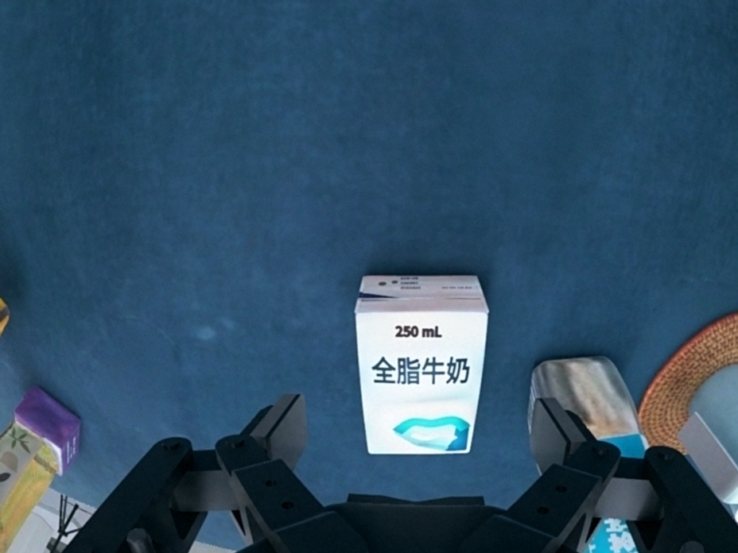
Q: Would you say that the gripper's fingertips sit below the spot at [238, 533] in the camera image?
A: no
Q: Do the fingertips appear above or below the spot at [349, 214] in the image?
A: below
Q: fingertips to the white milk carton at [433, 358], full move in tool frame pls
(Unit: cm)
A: right by 0.7 centimeters, up by 0.5 centimeters, forward by 5.5 centimeters
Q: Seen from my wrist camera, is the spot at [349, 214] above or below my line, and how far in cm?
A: up by 7.8 centimeters
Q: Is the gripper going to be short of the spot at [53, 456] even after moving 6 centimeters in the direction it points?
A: yes
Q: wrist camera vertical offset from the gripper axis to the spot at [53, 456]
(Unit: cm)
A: down by 13.8 centimeters
